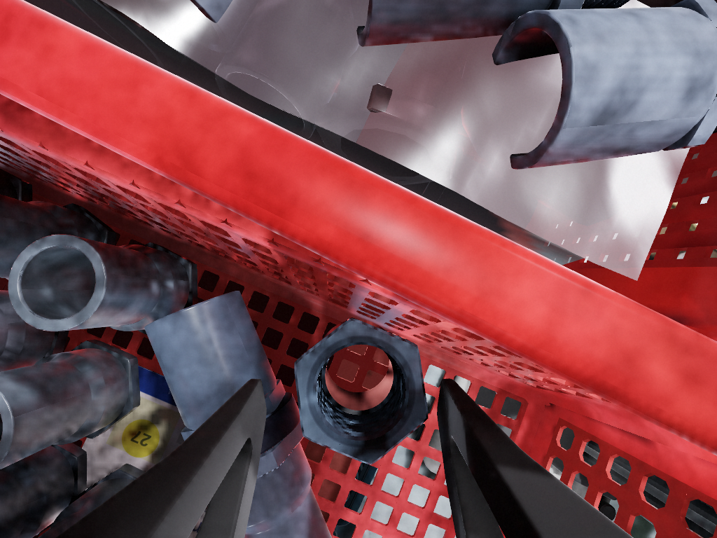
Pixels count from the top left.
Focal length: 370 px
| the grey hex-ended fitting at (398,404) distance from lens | 108 mm |
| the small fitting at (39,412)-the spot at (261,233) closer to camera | The spot at (261,233) |
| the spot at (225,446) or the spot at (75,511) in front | The spot at (225,446) |
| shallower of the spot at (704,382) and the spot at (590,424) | The spot at (704,382) |
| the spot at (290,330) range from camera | 158 mm |
